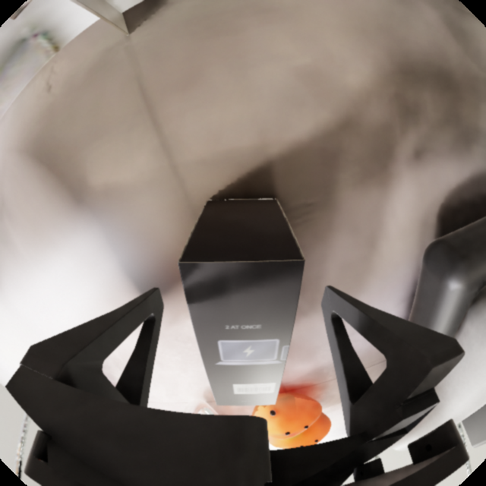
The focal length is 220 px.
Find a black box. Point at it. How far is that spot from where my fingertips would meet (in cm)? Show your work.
Where the fingertips would meet: pixel (242, 297), depth ≈ 11.6 cm
Black box: pixel (257, 260), depth ≈ 10.2 cm
Ahead = object depth - fingertip depth = 10.2 - 11.6 = -1.4 cm
Right of the fingertips ≈ 0.7 cm
Down from the fingertips ≈ -2.1 cm
Straight-line distance = sqrt(ahead^2 + right^2 + down^2) = sqrt((-1.4)^2 + 0.7^2 + (-2.1)^2) = 2.6 cm
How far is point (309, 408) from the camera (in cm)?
29.8
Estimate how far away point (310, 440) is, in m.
0.323
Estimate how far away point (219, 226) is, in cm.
13.7
